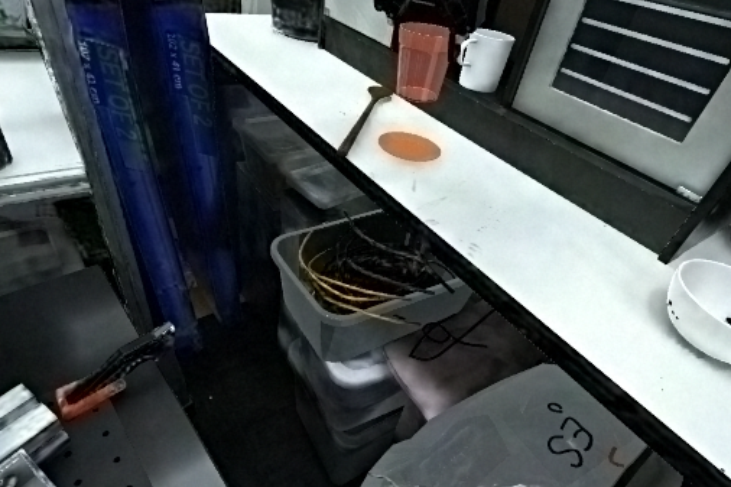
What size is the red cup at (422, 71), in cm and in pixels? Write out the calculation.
Physical size ≈ 10.8 cm
Opposite edges: (421, 102), (425, 23)
Apparent size = √((425 - 421)² + (102 - 23)²) = 79 px
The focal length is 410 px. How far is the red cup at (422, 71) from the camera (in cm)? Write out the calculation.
Depth = focal length × physical size / apparent size = 410 × 10.8 / 79 = 56.1 cm
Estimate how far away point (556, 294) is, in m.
0.435
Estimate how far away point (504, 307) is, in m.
0.432
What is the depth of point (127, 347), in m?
0.353
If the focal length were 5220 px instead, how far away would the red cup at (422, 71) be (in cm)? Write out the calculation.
Depth = focal length × physical size / apparent size = 5220 × 10.8 / 79 = 713.6 cm
